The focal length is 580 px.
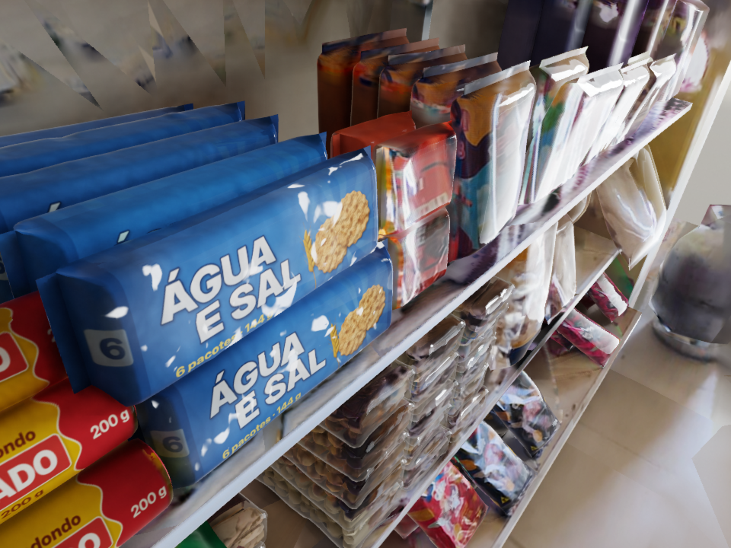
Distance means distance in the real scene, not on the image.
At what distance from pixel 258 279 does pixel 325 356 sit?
105 millimetres

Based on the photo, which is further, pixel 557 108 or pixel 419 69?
pixel 557 108

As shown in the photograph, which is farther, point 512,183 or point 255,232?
point 512,183

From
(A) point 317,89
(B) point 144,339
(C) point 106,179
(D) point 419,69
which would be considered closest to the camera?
(B) point 144,339

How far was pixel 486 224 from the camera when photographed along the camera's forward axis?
2.036 ft

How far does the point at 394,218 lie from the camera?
1.695 ft

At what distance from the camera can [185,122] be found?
0.473 m

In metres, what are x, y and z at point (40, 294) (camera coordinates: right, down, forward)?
(-0.157, 0.010, 0.295)

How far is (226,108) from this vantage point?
0.511 metres

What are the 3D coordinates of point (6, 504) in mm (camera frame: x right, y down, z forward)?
(-174, 112, 296)

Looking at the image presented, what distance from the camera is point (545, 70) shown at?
0.693m

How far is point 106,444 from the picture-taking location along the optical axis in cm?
33.2

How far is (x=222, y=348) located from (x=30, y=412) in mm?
106

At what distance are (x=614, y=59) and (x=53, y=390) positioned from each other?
110.1cm

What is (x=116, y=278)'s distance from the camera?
12.00 inches

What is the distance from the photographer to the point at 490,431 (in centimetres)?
117.6

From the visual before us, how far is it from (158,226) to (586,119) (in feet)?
1.863
